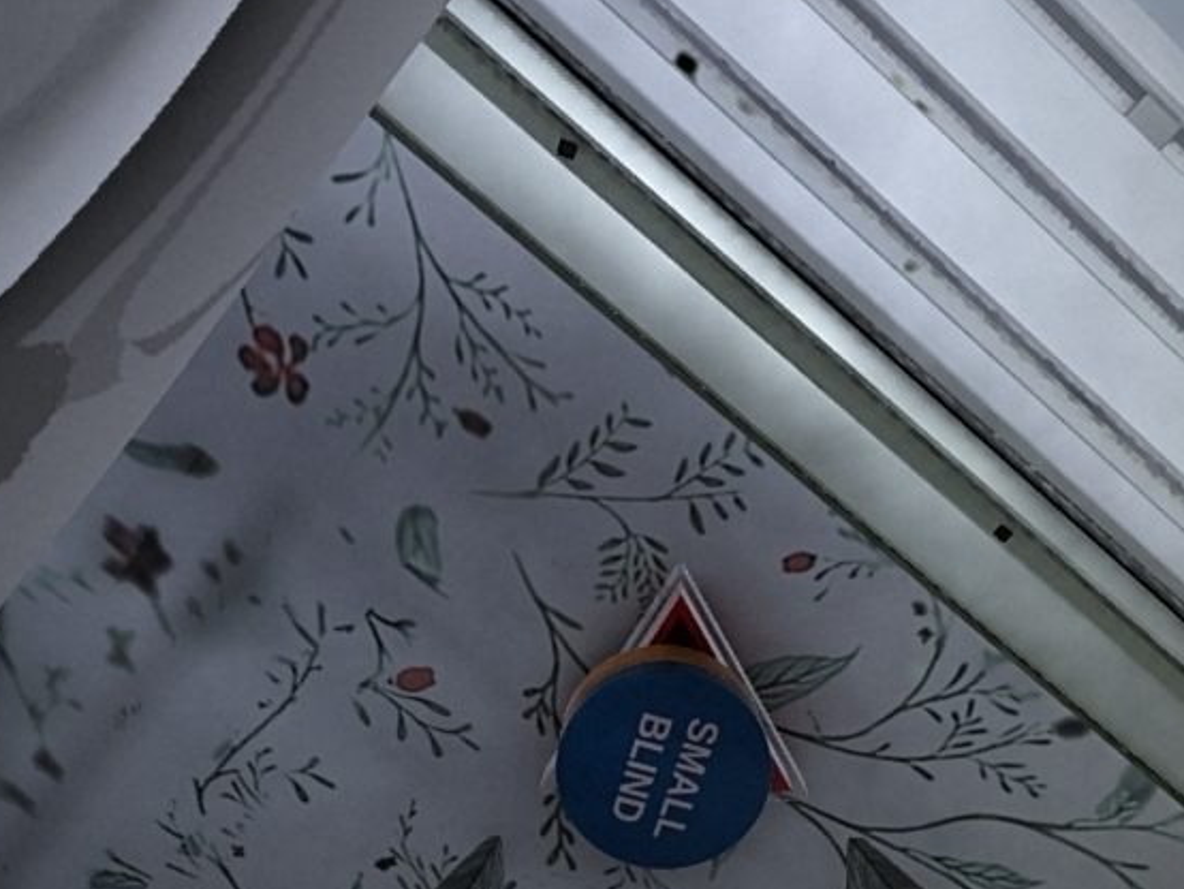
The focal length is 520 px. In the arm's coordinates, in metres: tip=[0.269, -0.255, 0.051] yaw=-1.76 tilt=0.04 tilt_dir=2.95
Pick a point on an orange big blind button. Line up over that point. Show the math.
Orange big blind button: at (682, 654)
Going straight down, the gripper lands at: (671, 784)
Error right in the picture ~ 0.003 m
Error up in the picture ~ 0.027 m
Picture right, in the arm's axes = (cos(yaw), sin(yaw)) = (cos(-1.76), sin(-1.76)) = (-0.188, -0.982)
Picture up, in the arm's axes = (-sin(yaw), cos(yaw)) = (0.982, -0.188)
Move = error right * picture right + error up * picture up = 0.003 * (-0.188, -0.982) + 0.027 * (0.982, -0.188) = (0.026, -0.008) m
Goal = tip + move = (0.269, -0.255) + (0.026, -0.008) = (0.295, -0.263) m
Distance to move = sqrt(0.026**2 + (-0.008)**2) = 0.027 m
Lined up to begin with (within 0.02 m)? 0.027 >= 0.02, so no
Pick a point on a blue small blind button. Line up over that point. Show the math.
Blue small blind button: at (648, 751)
Going straight down, the gripper lands at: (671, 784)
Error right in the picture ~ -0.005 m
Error up in the picture ~ 0.008 m
Picture right, in the arm's axes = (cos(yaw), sin(yaw)) = (cos(-1.76), sin(-1.76)) = (-0.188, -0.982)
Picture up, in the arm's axes = (-sin(yaw), cos(yaw)) = (0.982, -0.188)
Move = error right * picture right + error up * picture up = -0.005 * (-0.188, -0.982) + 0.008 * (0.982, -0.188) = (0.009, 0.003) m
Goal = tip + move = (0.269, -0.255) + (0.009, 0.003) = (0.278, -0.252) m
Distance to move = sqrt(0.009**2 + 0.003**2) = 0.009 m
Lined up to begin with (within 0.02 m)? 0.009 < 0.02, so yes
